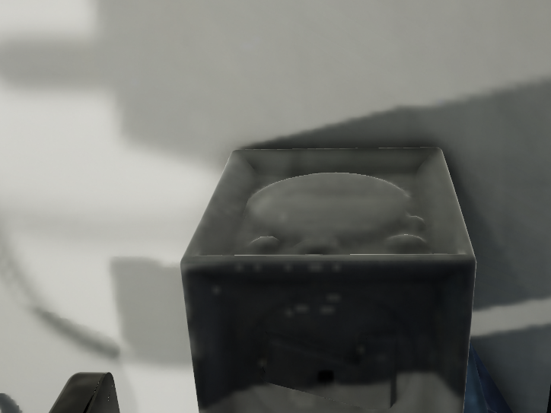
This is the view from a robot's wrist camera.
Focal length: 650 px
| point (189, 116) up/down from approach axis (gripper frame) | Up: 3.6 centimetres. |
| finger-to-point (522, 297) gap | 7.6 centimetres. |
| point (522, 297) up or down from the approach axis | Down. |
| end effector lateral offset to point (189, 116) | Left: 3.7 centimetres. |
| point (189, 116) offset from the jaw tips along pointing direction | 5.1 centimetres. |
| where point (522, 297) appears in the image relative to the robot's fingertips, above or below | Above. |
